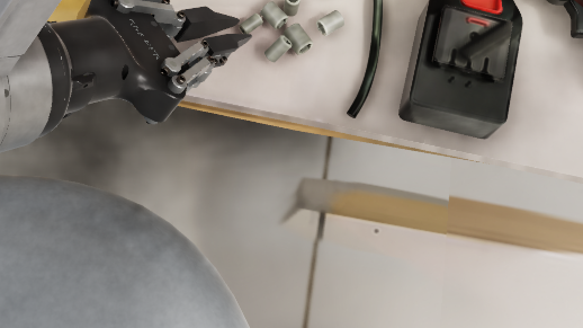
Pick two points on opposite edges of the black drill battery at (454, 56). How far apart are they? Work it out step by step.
Actual size ≈ 7.7 cm
Edges: (412, 47), (515, 69)
Size in pixels = √((515 - 412)² + (69 - 47)²) = 105 px
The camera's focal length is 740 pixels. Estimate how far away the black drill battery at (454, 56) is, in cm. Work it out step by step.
Depth = focal length × actual size / size in pixels = 740 × 7.7 / 105 = 54.3 cm
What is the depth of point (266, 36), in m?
0.560
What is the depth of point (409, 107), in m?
0.524
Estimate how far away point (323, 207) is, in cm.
81.7
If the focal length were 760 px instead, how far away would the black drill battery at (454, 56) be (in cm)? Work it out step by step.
Depth = focal length × actual size / size in pixels = 760 × 7.7 / 105 = 55.7 cm
